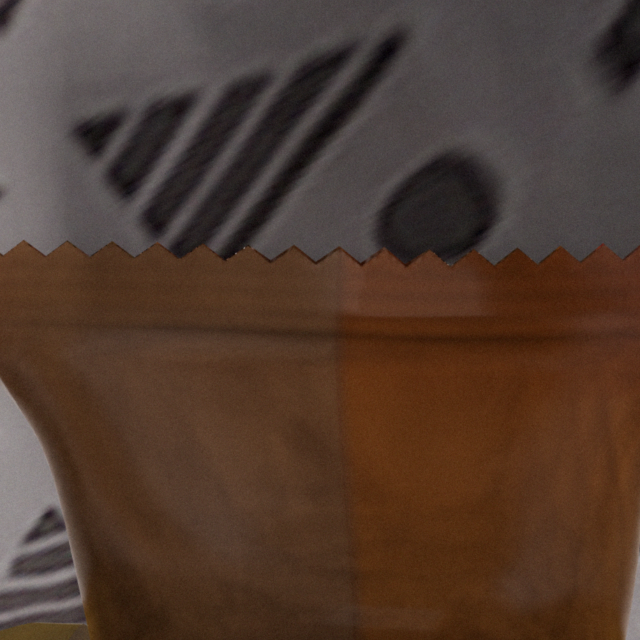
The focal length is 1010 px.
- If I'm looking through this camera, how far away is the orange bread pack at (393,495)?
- 5.8 cm.
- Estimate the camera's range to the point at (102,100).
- 13.6 cm.
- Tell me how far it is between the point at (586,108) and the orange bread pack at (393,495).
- 8.9 cm.
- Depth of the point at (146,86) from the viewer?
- 13.5 cm.
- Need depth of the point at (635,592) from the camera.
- 17.3 cm.
